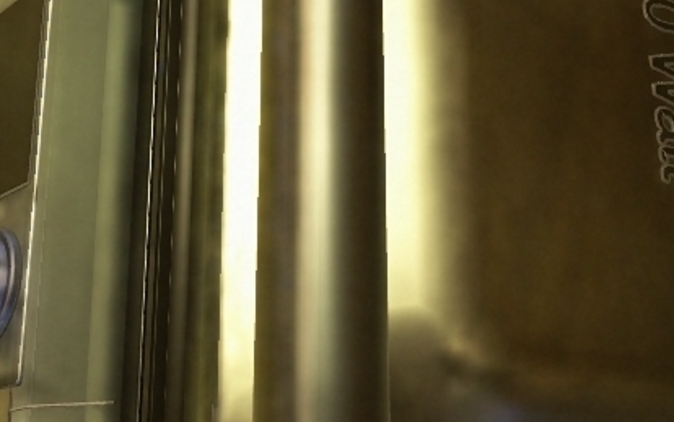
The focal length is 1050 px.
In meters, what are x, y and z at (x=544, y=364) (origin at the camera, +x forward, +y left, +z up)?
(0.229, -0.045, -0.033)

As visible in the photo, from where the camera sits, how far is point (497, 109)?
0.245 metres

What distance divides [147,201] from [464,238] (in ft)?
0.258

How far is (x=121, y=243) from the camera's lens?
0.263 metres

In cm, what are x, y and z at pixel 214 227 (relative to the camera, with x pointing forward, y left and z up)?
(23.0, 2.7, -0.4)

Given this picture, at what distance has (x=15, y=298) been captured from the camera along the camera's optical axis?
268 mm

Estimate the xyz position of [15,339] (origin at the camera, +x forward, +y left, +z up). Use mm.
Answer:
(264, 82, -33)

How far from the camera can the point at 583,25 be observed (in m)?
0.263

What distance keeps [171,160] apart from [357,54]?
9.8 cm

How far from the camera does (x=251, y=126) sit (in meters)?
0.237

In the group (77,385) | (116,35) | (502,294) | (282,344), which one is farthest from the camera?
(116,35)

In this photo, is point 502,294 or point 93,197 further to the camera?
point 93,197

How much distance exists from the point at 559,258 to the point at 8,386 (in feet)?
0.458

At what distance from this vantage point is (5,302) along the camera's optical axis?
0.267 meters

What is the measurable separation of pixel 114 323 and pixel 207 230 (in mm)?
43

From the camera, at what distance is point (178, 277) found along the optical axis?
0.798 feet

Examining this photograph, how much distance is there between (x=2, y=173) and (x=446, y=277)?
0.135 metres

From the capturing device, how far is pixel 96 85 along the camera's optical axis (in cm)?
27.6

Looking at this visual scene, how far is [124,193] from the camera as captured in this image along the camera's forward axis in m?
0.267

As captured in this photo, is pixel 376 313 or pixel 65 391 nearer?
pixel 376 313

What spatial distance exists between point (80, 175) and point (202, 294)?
6.2cm

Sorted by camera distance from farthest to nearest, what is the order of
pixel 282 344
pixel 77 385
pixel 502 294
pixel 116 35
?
1. pixel 116 35
2. pixel 77 385
3. pixel 502 294
4. pixel 282 344
